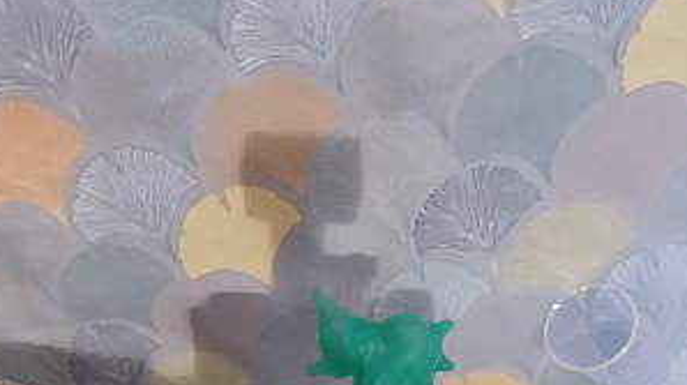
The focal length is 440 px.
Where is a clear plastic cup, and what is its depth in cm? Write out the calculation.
Pixel: (630, 374)
Edge pixels: (594, 380), (632, 302)
Size in the image = sqrt((632 - 594)^2 + (380 - 302)^2) = 87 px
Real size: about 3.6 cm
Depth = focal length * real size / size in the image = 440 * 3.6 / 87 = 18.2 cm
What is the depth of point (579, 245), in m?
0.193
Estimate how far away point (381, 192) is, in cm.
18.4
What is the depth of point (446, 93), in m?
0.169
